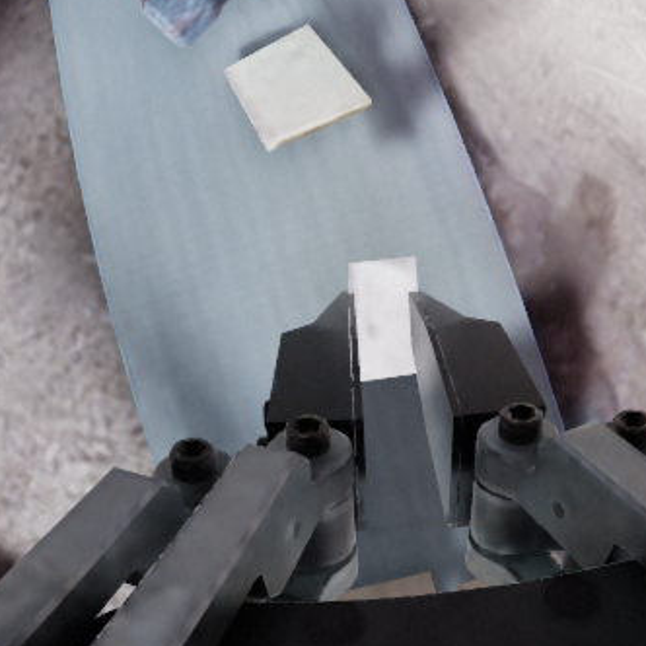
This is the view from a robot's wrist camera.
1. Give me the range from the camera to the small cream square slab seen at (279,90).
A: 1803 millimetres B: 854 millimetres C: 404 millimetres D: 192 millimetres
D: 192 millimetres
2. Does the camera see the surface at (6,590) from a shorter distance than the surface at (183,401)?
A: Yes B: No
A: Yes
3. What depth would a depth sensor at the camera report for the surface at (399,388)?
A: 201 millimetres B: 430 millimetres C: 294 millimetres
A: 201 millimetres
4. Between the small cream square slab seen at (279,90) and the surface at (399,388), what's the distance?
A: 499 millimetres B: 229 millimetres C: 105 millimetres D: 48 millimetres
C: 105 millimetres
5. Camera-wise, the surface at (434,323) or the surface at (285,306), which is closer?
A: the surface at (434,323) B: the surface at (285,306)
A: the surface at (434,323)
